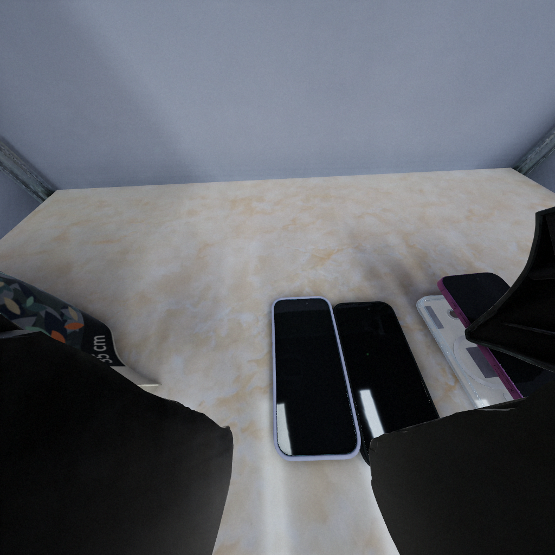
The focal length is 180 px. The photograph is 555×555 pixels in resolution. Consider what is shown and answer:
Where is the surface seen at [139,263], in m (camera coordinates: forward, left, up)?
(0.280, 0.221, 0.022)

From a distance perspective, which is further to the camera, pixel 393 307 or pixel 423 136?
pixel 423 136

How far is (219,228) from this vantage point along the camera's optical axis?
1.064ft

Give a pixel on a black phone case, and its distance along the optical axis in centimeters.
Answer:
[363, 454], 14.8 centimeters

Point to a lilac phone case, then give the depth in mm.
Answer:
[332, 457], 145 mm

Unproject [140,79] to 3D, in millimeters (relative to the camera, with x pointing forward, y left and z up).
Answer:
(304, 238, 342)

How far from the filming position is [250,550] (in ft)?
0.420

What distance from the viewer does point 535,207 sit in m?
0.352

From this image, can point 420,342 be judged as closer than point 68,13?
Yes

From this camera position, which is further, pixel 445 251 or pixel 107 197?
pixel 107 197

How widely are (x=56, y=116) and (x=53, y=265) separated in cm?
29.7

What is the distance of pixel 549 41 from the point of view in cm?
30.1

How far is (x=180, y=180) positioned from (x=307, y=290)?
437 mm

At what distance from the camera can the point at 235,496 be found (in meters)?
0.143

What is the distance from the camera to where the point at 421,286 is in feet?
0.825

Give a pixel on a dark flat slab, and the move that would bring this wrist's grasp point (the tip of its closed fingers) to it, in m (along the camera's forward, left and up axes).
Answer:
[391,361], offset (0.129, -0.114, -0.042)

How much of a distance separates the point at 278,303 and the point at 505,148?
704 millimetres

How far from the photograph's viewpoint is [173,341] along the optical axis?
21.1cm

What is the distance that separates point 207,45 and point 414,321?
0.516 meters

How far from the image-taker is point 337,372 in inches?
7.12
